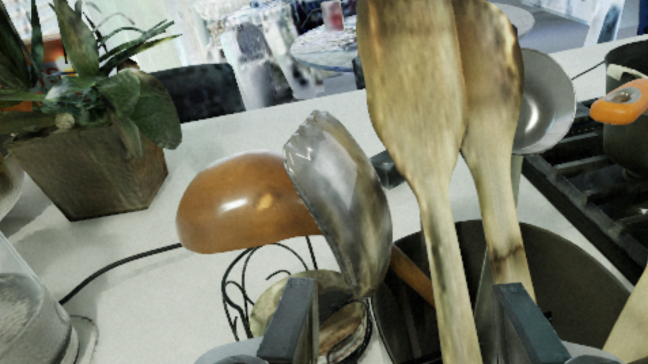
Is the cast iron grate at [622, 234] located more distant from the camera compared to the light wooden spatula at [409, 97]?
yes
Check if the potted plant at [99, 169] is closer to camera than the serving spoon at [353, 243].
no
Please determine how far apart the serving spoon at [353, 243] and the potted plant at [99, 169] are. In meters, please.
0.541
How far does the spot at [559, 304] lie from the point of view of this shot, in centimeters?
26.7
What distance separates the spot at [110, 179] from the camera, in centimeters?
67.7
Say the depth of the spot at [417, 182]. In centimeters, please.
26.2
